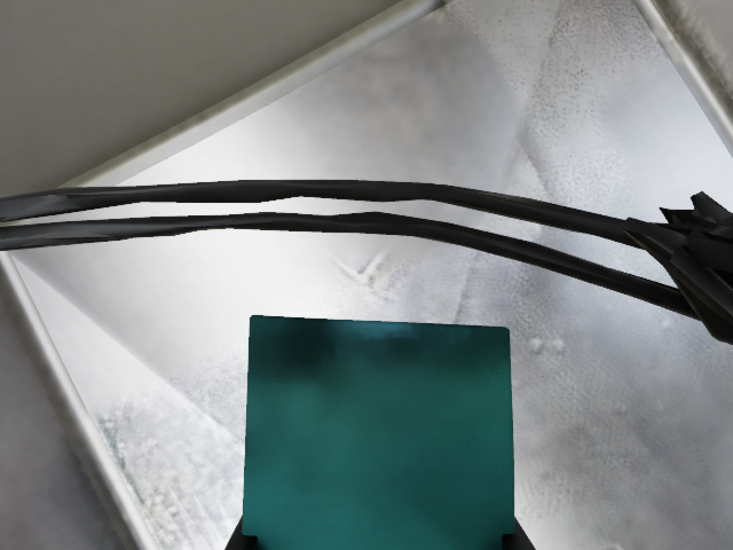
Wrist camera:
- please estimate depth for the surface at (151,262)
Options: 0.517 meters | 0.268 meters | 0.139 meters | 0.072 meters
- 0.268 meters
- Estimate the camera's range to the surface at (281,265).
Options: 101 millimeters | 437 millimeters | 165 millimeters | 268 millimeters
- 268 millimeters
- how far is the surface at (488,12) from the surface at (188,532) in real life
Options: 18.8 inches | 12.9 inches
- 12.9 inches
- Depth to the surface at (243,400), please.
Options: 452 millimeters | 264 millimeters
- 264 millimeters
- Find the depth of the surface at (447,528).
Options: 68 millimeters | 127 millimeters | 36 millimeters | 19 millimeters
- 127 millimeters
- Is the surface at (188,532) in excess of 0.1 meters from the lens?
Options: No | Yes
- Yes
